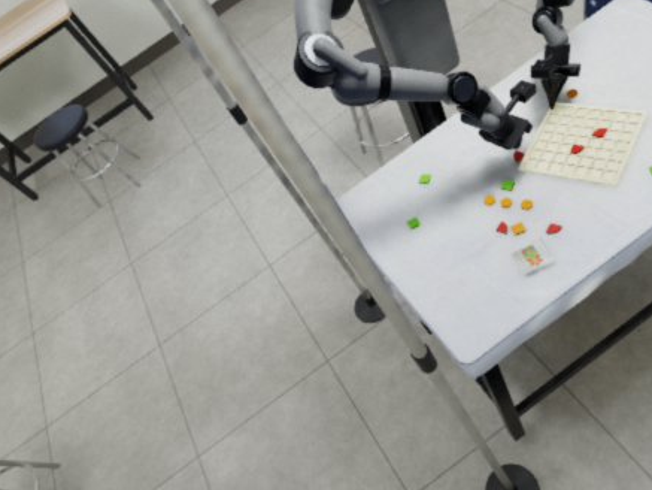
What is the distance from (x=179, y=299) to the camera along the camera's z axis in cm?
256.6

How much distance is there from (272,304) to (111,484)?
92.7 centimetres

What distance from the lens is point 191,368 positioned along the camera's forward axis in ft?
7.535

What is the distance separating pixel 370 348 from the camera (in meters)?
1.989

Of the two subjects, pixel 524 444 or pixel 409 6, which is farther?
pixel 524 444

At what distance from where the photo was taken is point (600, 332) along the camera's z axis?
1.663 metres

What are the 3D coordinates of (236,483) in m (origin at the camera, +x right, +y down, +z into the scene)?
(-0.316, 0.848, 1.905)

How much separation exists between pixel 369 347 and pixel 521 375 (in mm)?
568

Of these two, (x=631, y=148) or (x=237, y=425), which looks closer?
(x=631, y=148)

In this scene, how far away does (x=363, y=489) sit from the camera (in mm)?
1701

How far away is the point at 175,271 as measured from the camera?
2693 mm

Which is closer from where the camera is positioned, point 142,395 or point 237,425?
point 237,425

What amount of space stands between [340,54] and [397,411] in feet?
4.082

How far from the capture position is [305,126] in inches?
115.72

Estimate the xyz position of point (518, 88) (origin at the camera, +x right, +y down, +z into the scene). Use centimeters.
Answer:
(41.9, -33.8, 115.1)

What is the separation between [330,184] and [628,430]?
5.394 ft

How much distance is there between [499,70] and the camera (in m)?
2.571
